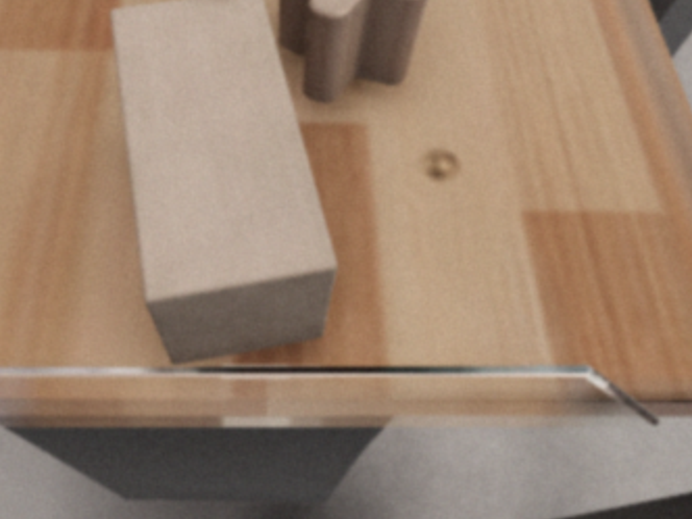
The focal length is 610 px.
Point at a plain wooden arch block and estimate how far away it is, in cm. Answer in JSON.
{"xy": [188, 142], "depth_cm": 9.8}
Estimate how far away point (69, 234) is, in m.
0.122
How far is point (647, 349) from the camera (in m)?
0.112
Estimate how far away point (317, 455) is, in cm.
39.7
